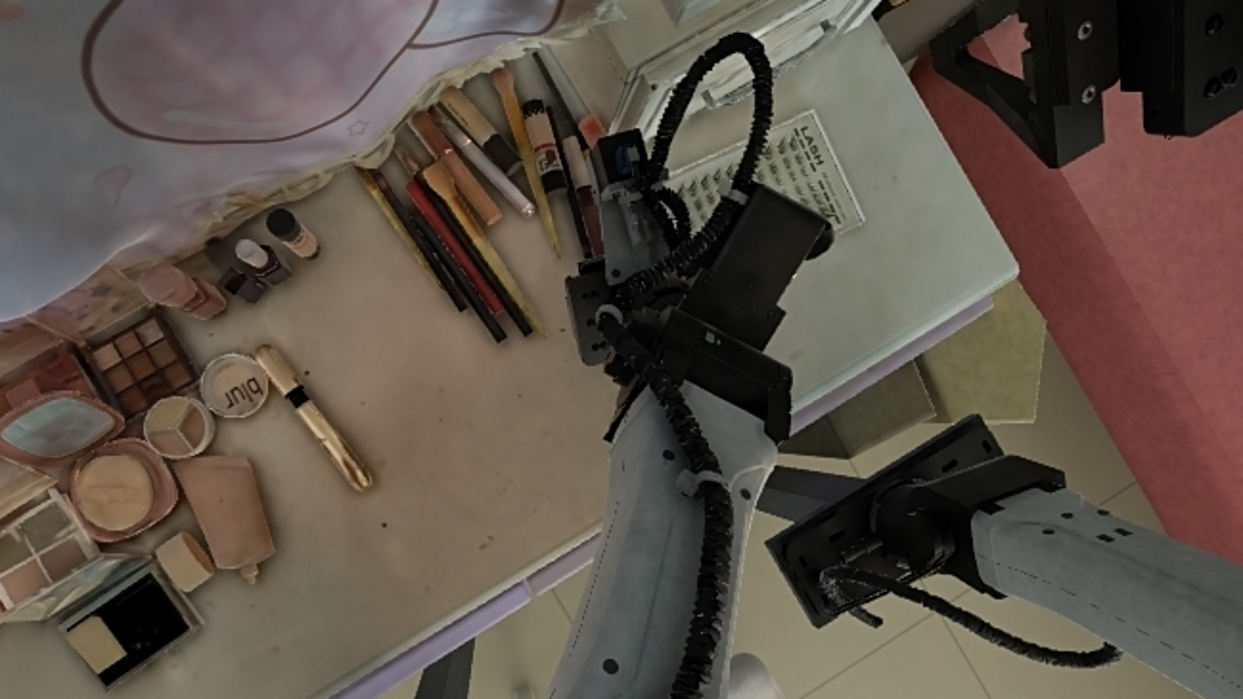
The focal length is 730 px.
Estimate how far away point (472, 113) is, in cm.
57.6
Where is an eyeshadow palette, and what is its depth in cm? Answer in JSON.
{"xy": [45, 560], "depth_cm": 55.1}
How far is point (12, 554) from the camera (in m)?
0.549
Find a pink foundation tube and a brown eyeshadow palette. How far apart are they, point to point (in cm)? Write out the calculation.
Pink foundation tube: at (242, 521), depth ≈ 55.1 cm
Brown eyeshadow palette: at (146, 380), depth ≈ 56.0 cm
Difference across the image ≈ 13.3 cm
Depth difference = 56.0 − 55.1 = 0.9 cm
Straight-line distance = √(difference across the image² + depth difference²) = √(13.3² + 0.9²) = 13.3 cm
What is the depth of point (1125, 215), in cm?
94.8
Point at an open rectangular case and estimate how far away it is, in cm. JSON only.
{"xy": [142, 617], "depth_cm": 55.4}
